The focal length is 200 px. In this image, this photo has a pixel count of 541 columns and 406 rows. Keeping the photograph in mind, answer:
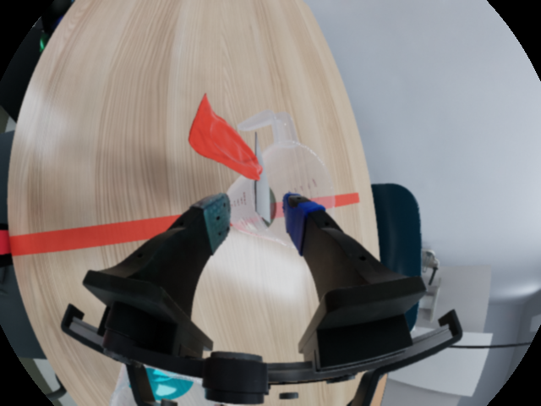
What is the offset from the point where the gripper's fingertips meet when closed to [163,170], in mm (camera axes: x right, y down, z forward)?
(-103, -28, 67)

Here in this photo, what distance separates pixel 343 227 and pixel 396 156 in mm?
854

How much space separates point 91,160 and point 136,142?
0.05 m

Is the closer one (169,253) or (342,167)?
(169,253)

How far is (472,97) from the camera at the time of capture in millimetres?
438

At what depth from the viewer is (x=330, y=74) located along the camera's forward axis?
1.318 feet

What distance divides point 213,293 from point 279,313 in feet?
0.32

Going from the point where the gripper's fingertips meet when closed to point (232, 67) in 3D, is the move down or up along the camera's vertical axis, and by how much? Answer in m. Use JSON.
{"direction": "up", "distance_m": 0.194}

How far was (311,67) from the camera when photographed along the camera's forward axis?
14.23 inches

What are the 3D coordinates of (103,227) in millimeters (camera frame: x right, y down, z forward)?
(-159, 23, 148)

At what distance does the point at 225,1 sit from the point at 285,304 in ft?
1.81

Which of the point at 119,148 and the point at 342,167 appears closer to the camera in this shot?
the point at 119,148

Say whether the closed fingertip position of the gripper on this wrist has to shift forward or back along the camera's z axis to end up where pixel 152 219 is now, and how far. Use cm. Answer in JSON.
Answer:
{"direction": "forward", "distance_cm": 5.6}

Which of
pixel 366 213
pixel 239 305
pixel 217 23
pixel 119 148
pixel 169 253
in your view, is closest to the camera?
pixel 169 253

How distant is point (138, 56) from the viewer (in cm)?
17.4

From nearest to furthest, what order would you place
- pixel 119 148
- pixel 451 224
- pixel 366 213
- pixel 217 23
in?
pixel 119 148 < pixel 217 23 < pixel 366 213 < pixel 451 224

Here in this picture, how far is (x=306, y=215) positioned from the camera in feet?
0.29

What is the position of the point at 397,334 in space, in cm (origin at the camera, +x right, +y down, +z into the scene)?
(3.8, 3.9, 4.3)

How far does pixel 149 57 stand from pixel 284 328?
0.41 metres

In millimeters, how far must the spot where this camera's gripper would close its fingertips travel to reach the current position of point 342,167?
284

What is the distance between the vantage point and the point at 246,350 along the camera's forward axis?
0.693 ft

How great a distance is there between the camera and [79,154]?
13.7cm

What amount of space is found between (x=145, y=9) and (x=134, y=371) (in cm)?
41.1

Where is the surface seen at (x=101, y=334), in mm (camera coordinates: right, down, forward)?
(-55, 42, 40)

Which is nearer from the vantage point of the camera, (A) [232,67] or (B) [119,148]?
(B) [119,148]

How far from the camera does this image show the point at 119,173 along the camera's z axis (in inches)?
6.41

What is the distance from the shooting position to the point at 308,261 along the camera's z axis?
9.7 cm
